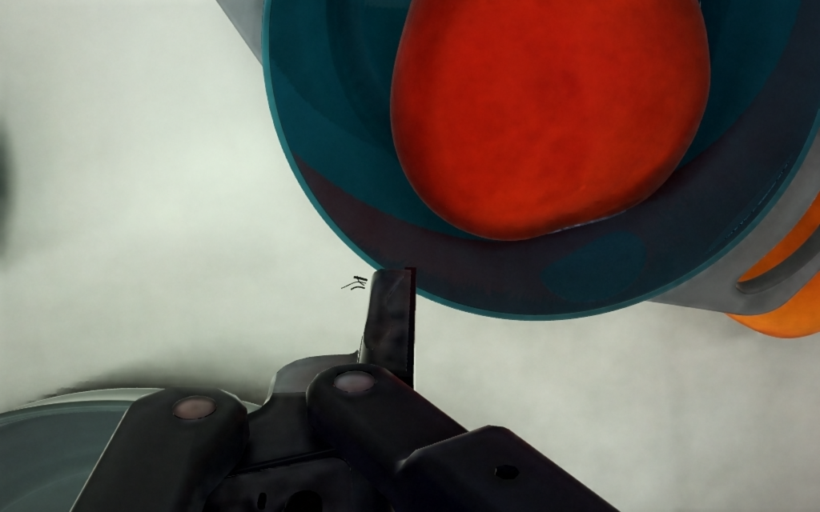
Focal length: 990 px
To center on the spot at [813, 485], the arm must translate right.
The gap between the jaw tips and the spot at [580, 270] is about 0.059 m.
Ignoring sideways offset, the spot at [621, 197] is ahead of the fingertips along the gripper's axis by 0.055 m.
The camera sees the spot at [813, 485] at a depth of 0.320 m.
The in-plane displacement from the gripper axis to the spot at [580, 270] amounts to 0.001 m right and 0.018 m down.
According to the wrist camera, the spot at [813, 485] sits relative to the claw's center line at 0.117 m down.
